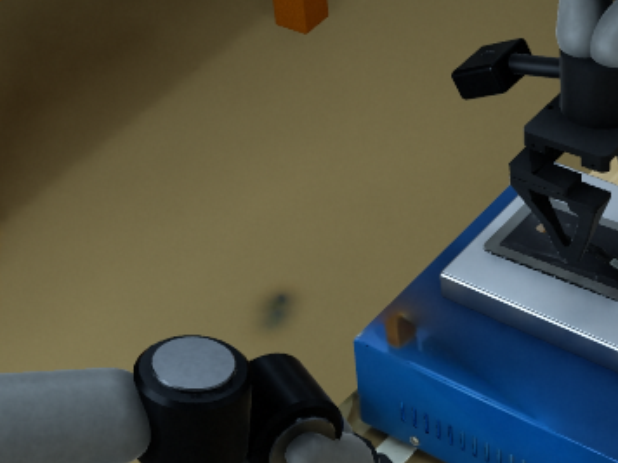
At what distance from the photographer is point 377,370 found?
4.418 feet

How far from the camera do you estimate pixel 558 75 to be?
127.4 cm

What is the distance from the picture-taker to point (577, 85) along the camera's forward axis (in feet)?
4.065

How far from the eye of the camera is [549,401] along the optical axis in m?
1.277

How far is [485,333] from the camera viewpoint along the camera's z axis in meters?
1.336

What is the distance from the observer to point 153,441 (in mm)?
1010

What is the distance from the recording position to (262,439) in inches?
40.70

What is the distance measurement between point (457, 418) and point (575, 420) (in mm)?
92

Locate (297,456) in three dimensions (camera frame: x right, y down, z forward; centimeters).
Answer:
(-0.6, 12.3, 103.4)

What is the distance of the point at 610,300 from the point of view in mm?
1316

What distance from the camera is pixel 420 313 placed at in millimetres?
1360

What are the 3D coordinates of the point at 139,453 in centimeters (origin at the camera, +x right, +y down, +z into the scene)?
(-9.0, 11.8, 101.1)

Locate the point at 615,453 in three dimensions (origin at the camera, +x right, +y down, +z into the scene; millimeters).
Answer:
(198, 144, 1234)
